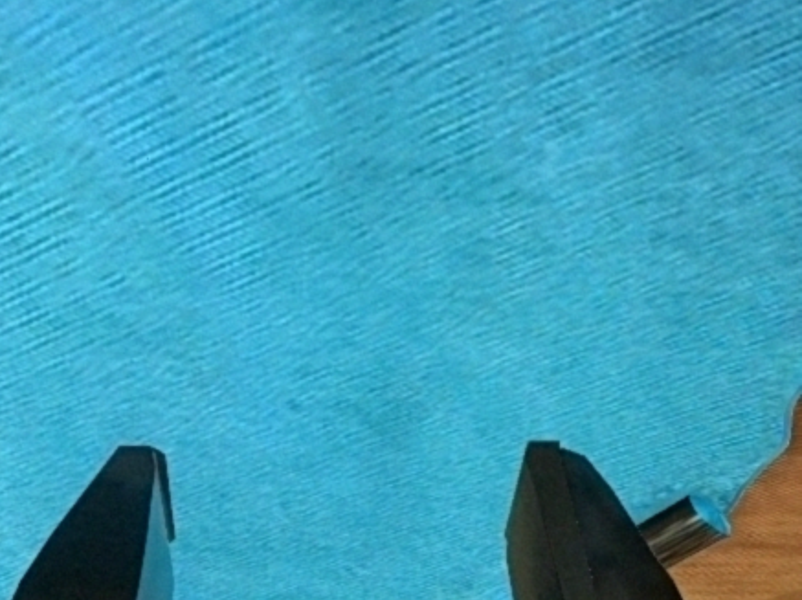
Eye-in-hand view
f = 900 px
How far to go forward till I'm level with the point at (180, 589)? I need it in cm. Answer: 7.1cm
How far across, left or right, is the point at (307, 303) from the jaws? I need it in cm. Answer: 0.7cm to the left
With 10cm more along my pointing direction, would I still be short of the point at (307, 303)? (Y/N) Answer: N
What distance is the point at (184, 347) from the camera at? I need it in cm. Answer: 21.4cm
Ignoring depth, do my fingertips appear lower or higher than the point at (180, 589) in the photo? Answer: higher
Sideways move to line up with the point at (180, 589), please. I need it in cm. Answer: 4.6cm to the left
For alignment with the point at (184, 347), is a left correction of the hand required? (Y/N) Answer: Y
